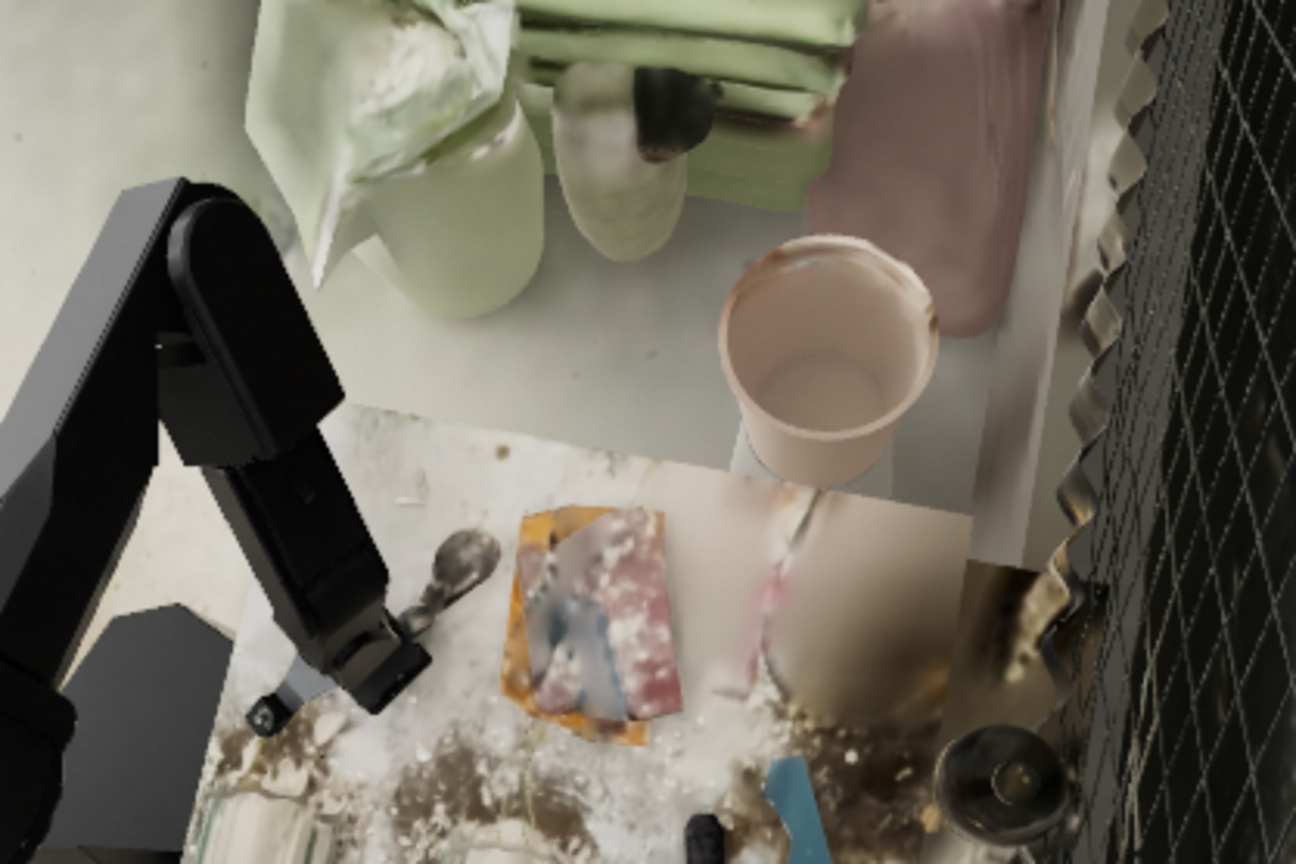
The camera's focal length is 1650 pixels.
Does the pale pink bucket near 840,362 stretch wider than 0.13 m? Reply YES or NO.

YES

What's the depth of the pale green bag near 374,101 in this frame?

~1.92 m

